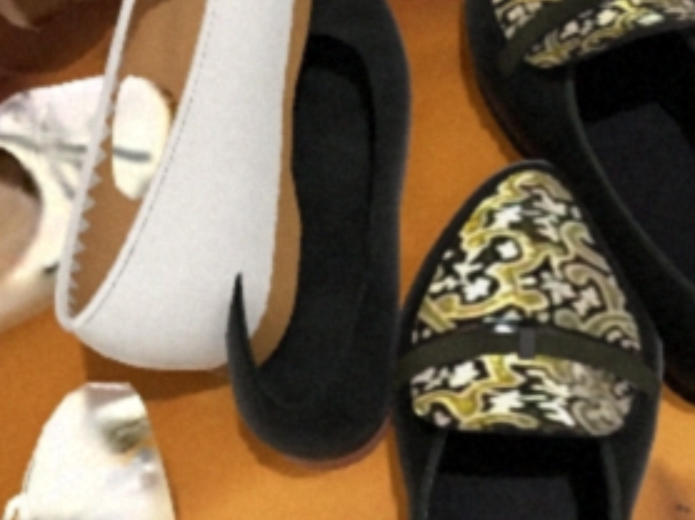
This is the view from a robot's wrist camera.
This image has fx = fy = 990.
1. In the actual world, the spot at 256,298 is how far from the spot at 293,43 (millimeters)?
105
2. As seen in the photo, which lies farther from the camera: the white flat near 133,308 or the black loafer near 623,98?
black loafer
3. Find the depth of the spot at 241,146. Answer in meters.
0.339
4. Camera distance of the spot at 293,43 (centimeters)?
37.7
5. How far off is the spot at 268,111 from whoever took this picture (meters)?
0.357
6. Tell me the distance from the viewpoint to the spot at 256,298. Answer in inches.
13.0
